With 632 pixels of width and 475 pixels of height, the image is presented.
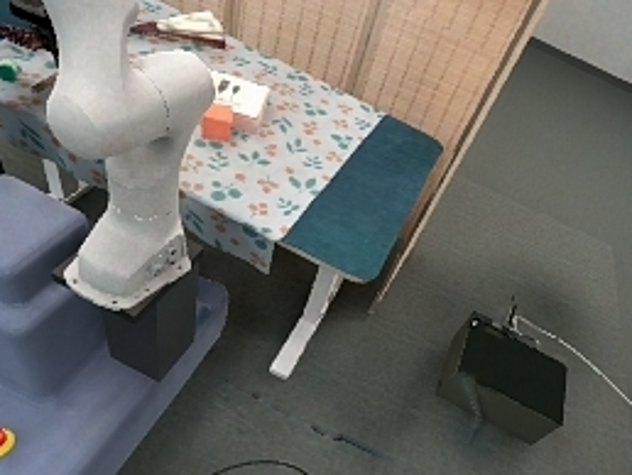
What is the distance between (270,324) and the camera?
182.6 centimetres

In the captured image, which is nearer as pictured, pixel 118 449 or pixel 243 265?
pixel 118 449

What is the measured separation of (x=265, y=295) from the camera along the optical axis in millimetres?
1914

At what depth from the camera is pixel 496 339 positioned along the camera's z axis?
5.611 feet

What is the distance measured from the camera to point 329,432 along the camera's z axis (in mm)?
1581

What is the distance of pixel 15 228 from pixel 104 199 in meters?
1.14

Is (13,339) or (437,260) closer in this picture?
(13,339)

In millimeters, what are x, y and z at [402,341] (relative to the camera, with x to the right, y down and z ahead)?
(375, 434, 1888)

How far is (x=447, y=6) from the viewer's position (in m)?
1.54

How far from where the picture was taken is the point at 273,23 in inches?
70.02

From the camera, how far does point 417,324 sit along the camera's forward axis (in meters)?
1.96

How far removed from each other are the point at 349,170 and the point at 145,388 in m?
0.77

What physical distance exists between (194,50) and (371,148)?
0.63 m

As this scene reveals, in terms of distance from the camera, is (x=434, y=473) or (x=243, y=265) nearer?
(x=434, y=473)

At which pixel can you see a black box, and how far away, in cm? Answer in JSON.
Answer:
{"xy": [498, 388], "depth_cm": 157.5}

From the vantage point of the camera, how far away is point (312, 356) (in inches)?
69.53

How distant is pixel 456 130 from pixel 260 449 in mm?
1345

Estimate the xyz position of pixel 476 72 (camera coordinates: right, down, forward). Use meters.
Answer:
(0.587, -0.579, 1.651)
